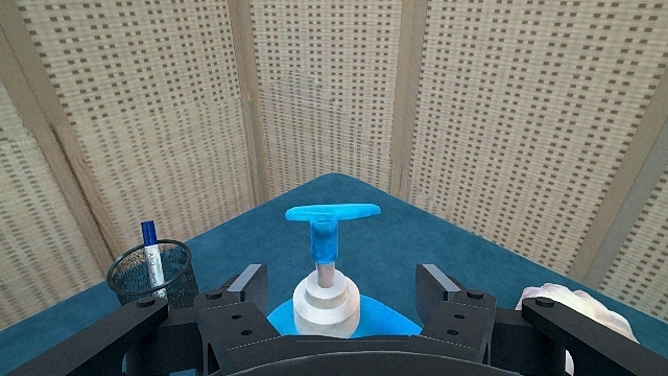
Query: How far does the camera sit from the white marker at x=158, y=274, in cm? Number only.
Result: 42.1
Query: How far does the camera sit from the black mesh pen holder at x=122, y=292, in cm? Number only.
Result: 36.4
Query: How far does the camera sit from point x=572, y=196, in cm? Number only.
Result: 80.7
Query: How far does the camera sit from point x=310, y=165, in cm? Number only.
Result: 115.8
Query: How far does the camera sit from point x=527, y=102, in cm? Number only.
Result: 79.2
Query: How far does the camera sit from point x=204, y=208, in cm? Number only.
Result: 104.5
